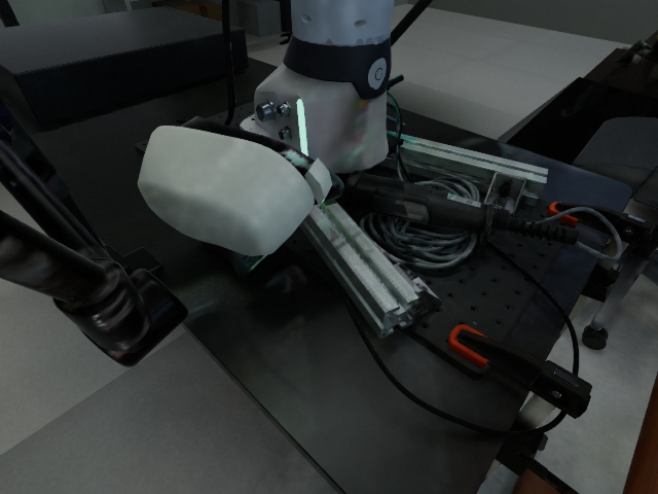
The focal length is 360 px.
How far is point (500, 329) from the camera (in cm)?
34.5
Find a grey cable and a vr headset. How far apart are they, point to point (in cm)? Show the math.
Grey cable: at (397, 236), depth: about 40.7 cm
Vr headset: at (212, 167), depth: about 28.7 cm
Difference in the image plane: about 17.6 cm
Depth difference = 40.7 - 28.7 = 12.0 cm
Distance = sqrt(difference in the image plane^2 + depth difference^2) = sqrt(17.6^2 + 12.0^2) = 21.3 cm
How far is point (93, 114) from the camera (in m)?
0.711
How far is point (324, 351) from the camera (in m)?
0.339
